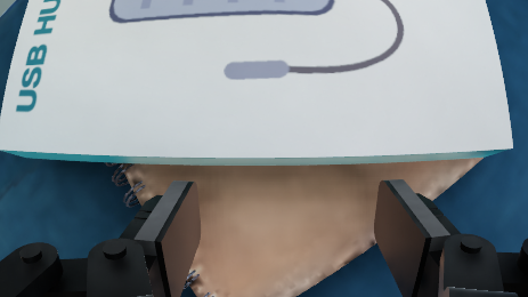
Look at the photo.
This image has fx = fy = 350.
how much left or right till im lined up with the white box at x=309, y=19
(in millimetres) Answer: Right by 8 mm.
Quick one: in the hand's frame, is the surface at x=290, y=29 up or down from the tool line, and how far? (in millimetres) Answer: Up by 56 mm.
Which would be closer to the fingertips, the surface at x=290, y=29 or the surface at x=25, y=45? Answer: The surface at x=290, y=29.
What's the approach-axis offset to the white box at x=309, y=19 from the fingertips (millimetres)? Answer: About 24 mm.
